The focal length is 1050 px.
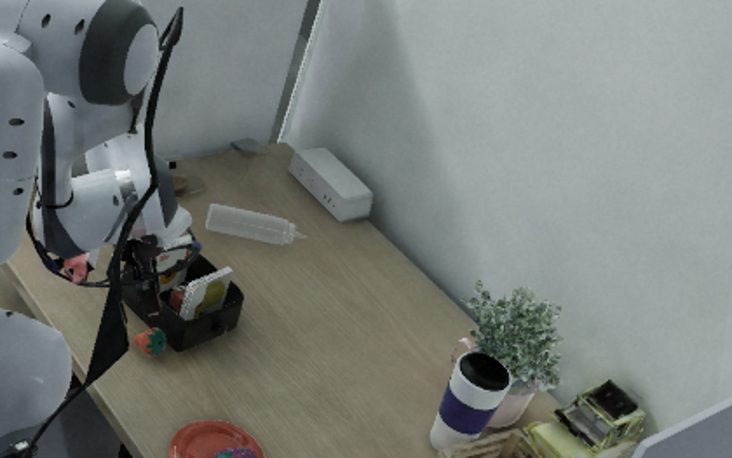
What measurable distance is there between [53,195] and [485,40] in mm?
921

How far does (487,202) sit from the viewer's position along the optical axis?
6.414 ft

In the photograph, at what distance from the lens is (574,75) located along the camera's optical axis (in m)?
1.764

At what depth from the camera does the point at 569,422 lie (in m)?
1.719

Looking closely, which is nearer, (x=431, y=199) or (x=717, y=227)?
(x=717, y=227)

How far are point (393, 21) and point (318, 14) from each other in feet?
0.723

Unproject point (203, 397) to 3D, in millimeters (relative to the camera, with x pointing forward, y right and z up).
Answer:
(1616, -251, -260)

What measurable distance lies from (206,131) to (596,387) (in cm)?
93.5

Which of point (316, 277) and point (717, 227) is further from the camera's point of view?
point (316, 277)

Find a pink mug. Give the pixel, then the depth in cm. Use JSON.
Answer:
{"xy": [537, 338], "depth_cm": 169.5}

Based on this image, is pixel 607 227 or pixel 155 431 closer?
pixel 155 431

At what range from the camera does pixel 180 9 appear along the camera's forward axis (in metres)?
1.034

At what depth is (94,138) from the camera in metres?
1.167

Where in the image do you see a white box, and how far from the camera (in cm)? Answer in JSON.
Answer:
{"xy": [344, 192], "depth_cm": 210.6}

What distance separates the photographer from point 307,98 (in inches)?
89.44

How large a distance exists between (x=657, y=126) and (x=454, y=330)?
535 millimetres

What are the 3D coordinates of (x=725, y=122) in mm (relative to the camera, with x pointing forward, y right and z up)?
(1586, 532, 158)

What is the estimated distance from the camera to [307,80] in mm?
2261

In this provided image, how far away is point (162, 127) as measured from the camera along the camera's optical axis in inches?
81.60

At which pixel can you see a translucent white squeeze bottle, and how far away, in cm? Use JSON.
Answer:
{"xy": [246, 218], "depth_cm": 194.6}

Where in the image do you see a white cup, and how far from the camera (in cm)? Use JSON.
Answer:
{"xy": [466, 413], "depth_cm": 161.5}
